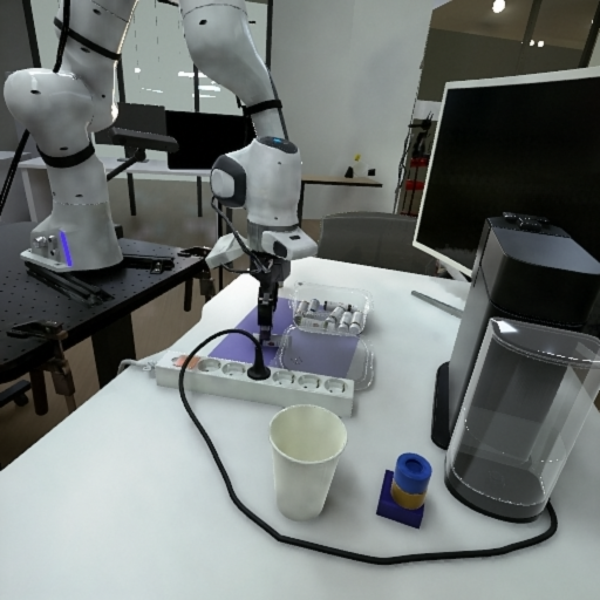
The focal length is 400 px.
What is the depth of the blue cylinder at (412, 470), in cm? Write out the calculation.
Physical size ≈ 4.3 cm
Opposite edges: (407, 492), (417, 454)
Apparent size = √((417 − 407)² + (492 − 454)²) = 39 px
Distance = focal length × physical size ÷ apparent size = 400 × 4.3 ÷ 39 = 44.1 cm
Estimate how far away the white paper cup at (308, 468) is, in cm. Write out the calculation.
Physical size ≈ 13.0 cm
Opposite edges: (308, 404), (308, 521)
Apparent size = 521 − 404 = 117 px
Distance = focal length × physical size ÷ apparent size = 400 × 13.0 ÷ 117 = 44.4 cm
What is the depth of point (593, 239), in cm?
63.2
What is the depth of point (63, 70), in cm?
78.8
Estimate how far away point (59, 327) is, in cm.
66.9
